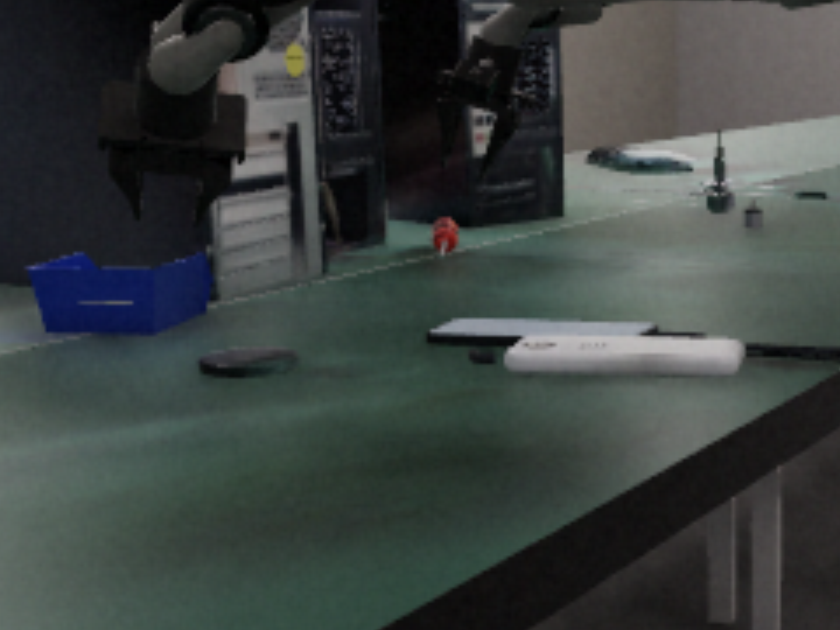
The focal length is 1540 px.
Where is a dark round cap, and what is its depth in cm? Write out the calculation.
Pixel: (260, 358)
Edges: (200, 362), (300, 362)
Apparent span = 300 - 200 = 100 px
Actual span ≈ 6.8 cm
Depth = focal length · actual span / apparent span = 1540 · 6.8 / 100 = 104.7 cm
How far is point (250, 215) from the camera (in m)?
1.420
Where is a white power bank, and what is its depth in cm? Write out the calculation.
Pixel: (708, 355)
Edges: (504, 357), (745, 357)
Apparent span = 745 - 504 = 241 px
Actual span ≈ 16.6 cm
Depth = focal length · actual span / apparent span = 1540 · 16.6 / 241 = 106.1 cm
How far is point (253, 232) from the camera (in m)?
1.426
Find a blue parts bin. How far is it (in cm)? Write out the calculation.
Pixel: (57, 281)
Edges: (35, 294), (209, 294)
Apparent span = 209 - 35 = 174 px
Actual span ≈ 14.2 cm
Depth = focal length · actual span / apparent span = 1540 · 14.2 / 174 = 125.7 cm
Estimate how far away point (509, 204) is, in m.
1.932
